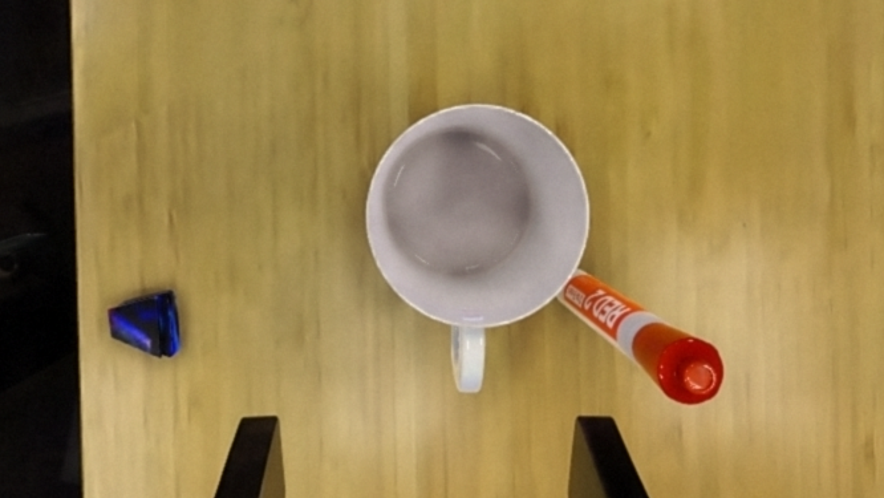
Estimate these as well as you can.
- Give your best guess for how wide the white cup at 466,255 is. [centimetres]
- approximately 7.5 centimetres
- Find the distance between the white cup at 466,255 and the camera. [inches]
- approximately 10.6 inches
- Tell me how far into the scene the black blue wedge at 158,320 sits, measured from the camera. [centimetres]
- approximately 27.0 centimetres
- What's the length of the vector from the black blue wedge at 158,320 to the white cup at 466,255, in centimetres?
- approximately 13.9 centimetres
